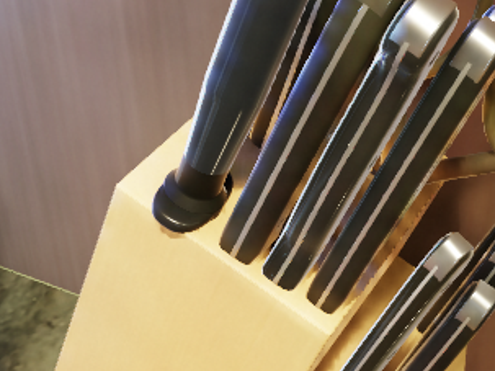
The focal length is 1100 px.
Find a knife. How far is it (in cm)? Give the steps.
Pixel: (345, 164)
Endpoints: (338, 127), (381, 151)
Size in pixels = √((381 − 338)² + (151 − 127)²) = 49 px
Physical size ≈ 1.5 cm
Distance from the camera = focal length × physical size ÷ size in pixels = 1100 × 1.5 ÷ 49 = 33.7 cm
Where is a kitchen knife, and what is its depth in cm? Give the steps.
Pixel: (387, 196)
Endpoints: (388, 153), (426, 177)
Size in pixels = √((426 − 388)² + (177 − 153)²) = 45 px
Physical size ≈ 1.3 cm
Distance from the camera = focal length × physical size ÷ size in pixels = 1100 × 1.3 ÷ 45 = 31.8 cm
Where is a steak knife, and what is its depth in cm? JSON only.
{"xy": [402, 316], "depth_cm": 35.0}
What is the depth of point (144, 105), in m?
0.536
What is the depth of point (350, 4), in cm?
29.2
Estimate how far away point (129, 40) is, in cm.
51.7
